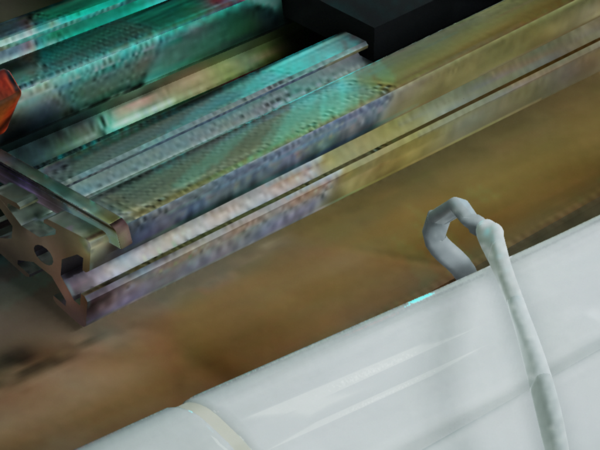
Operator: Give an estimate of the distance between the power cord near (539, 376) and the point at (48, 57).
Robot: 357mm
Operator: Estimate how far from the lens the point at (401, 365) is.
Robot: 483mm
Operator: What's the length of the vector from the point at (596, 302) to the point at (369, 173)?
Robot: 286mm
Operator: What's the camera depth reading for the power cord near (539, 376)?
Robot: 454mm
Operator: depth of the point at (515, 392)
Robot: 479mm
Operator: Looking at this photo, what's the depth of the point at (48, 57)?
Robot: 776mm
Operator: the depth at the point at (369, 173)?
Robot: 785mm
